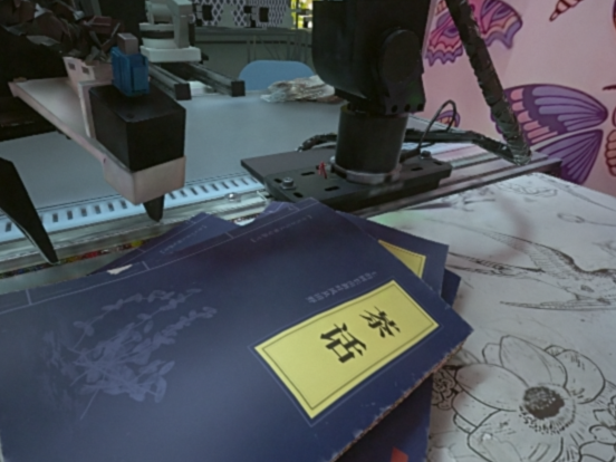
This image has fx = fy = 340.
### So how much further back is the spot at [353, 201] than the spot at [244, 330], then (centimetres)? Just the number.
19

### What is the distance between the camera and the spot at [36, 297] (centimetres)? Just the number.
13

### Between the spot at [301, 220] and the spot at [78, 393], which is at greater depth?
spot at [301, 220]

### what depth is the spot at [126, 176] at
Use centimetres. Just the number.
15

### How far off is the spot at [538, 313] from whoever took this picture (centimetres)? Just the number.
22

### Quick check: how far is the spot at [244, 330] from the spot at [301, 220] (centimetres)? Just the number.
10

